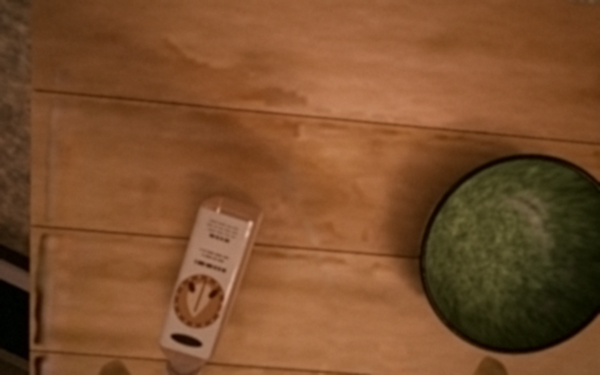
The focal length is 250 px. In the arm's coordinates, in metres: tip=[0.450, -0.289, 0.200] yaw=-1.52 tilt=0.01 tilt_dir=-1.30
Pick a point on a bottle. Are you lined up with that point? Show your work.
Bottle: at (237, 226)
Going straight down, the gripper lands at: (298, 249)
Gap right in the image: about -0.056 m
Gap up in the image: about 0.042 m
Image right, in the arm's axes = (cos(yaw), sin(yaw)) = (cos(-1.52), sin(-1.52)) = (0.051, -0.999)
Image up, in the arm's axes = (-sin(yaw), cos(yaw)) = (0.999, 0.051)
Move = gap right * image right + gap up * image up = -0.056 * (0.051, -0.999) + 0.042 * (0.999, 0.051) = (0.039, 0.058) m
New position = tip + move = (0.450, -0.289) + (0.039, 0.058) = (0.489, -0.231) m
Length of the move = sqrt(0.039^2 + 0.058^2) = 0.070 m
Lined up (within 0.02 m)? 0.070 >= 0.02, so no
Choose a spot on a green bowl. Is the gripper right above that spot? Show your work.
Green bowl: at (527, 282)
Going straight down, the gripper lands at: (298, 249)
Gap right in the image: about 0.261 m
Gap up in the image: about -0.036 m
Image right, in the arm's axes = (cos(yaw), sin(yaw)) = (cos(-1.52), sin(-1.52)) = (0.051, -0.999)
Image up, in the arm's axes = (-sin(yaw), cos(yaw)) = (0.999, 0.051)
Move = gap right * image right + gap up * image up = 0.261 * (0.051, -0.999) + (-0.036) * (0.999, 0.051) = (-0.023, -0.263) m
New position = tip + move = (0.450, -0.289) + (-0.023, -0.263) = (0.427, -0.552) m
Length of the move = sqrt((-0.023)^2 + (-0.263)^2) = 0.264 m
Lined up (within 0.02 m)? 0.264 >= 0.02, so no
